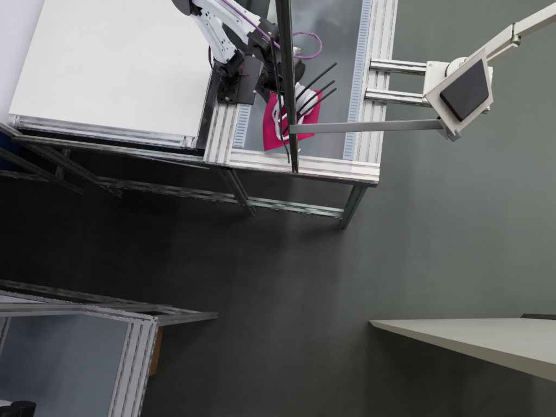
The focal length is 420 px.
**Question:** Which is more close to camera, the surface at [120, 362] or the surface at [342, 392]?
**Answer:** surface at [120, 362]

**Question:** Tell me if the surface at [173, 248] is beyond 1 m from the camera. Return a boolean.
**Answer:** true

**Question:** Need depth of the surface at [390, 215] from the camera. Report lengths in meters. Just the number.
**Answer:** 2.25

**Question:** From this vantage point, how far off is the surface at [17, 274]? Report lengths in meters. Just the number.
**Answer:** 2.32

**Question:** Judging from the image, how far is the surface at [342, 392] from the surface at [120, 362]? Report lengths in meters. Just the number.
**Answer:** 1.21

